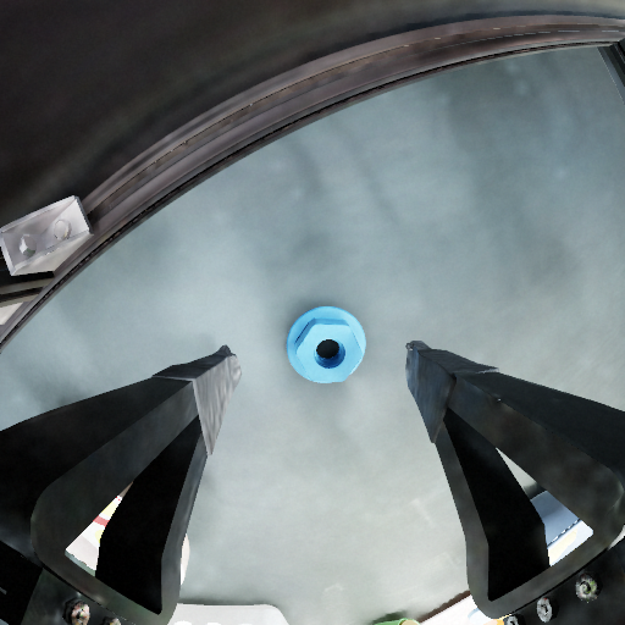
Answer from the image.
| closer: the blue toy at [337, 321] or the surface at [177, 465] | the surface at [177, 465] |
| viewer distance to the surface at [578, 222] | 140 mm |
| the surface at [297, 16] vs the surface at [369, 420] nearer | the surface at [297, 16] |
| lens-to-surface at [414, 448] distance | 156 mm |
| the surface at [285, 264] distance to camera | 134 mm |
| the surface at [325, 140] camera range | 126 mm |
